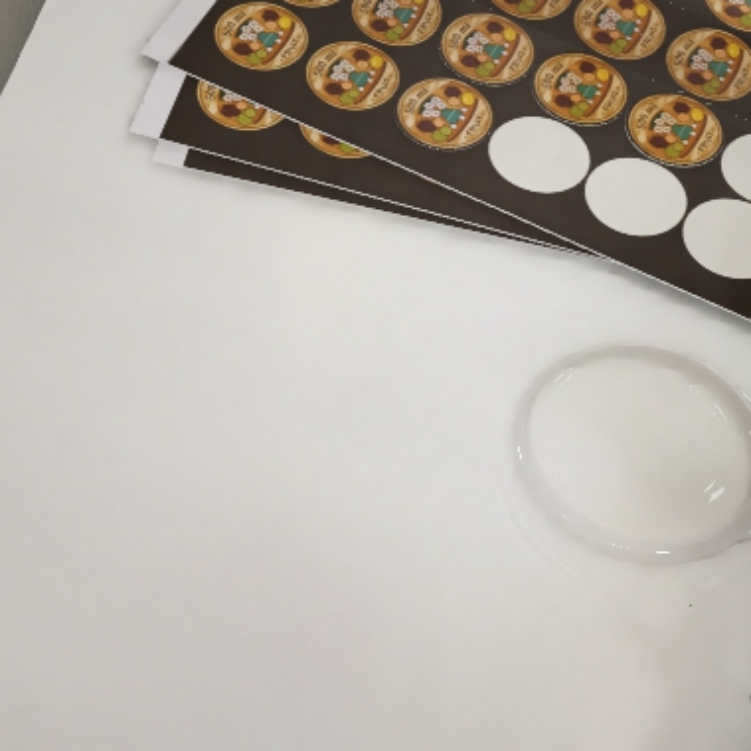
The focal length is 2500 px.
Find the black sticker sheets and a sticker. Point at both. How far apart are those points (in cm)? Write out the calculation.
Black sticker sheets: at (172, 105), depth ≈ 154.7 cm
Sticker: at (449, 103), depth ≈ 157.1 cm
Gap in the image plane ≈ 17.2 cm
Depth gap = 157.1 − 154.7 = 2.4 cm
Total distance = √(gap in the image plane² + depth gap²) = √(17.2² + 2.4²) = 17.4 cm
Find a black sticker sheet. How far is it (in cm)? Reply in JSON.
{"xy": [228, 166], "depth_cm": 152.5}
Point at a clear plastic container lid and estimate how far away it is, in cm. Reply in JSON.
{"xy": [617, 475], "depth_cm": 140.9}
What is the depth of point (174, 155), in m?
1.53
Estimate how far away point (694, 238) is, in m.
1.53
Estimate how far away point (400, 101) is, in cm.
156.8
